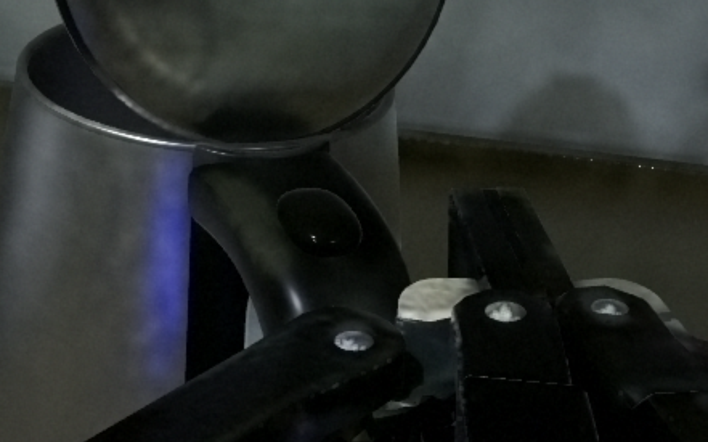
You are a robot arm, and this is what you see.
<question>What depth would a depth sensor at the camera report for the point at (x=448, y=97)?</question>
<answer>522 millimetres.</answer>
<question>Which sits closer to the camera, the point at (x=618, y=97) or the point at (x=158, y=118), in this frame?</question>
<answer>The point at (x=158, y=118).</answer>
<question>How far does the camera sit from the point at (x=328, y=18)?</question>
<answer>246 millimetres.</answer>
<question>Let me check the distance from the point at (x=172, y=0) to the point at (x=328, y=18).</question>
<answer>38 millimetres.</answer>
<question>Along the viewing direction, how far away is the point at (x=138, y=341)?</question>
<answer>262 millimetres.</answer>
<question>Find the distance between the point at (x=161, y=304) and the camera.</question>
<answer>258 millimetres.</answer>
